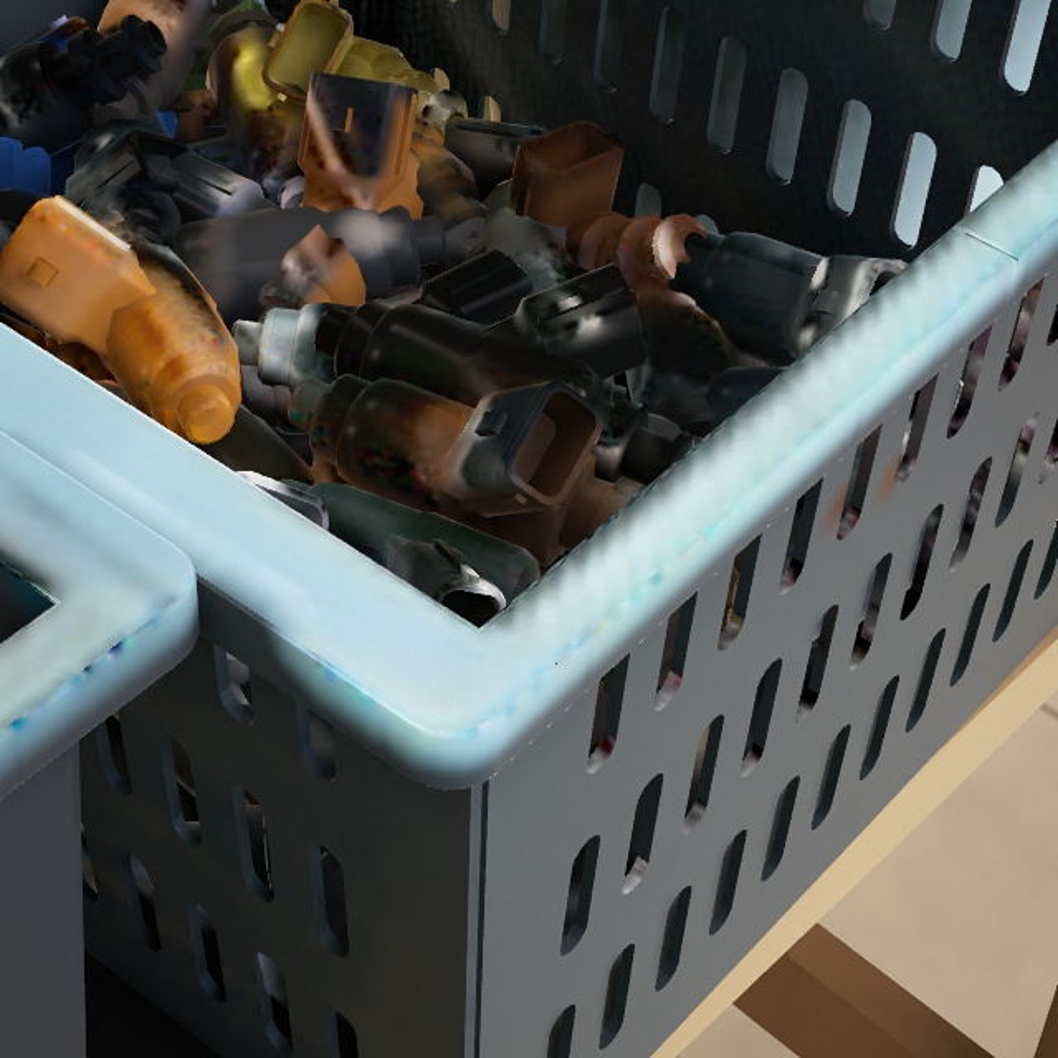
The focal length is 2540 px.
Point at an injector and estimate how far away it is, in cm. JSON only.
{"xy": [123, 280], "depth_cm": 37.7}
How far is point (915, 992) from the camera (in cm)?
149.0
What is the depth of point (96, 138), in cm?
43.0
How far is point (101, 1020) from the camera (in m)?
0.359
